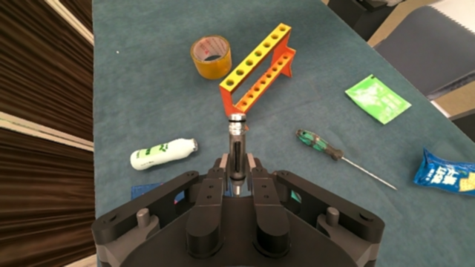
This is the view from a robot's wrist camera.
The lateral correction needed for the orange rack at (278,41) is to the right.
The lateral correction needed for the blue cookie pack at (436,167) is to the right.
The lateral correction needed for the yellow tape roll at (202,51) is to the left.
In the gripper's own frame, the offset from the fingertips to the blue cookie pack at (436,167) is 32.2 cm to the right, 3.9 cm down and 7.5 cm forward.
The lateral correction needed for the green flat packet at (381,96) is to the right.
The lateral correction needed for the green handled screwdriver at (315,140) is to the right.
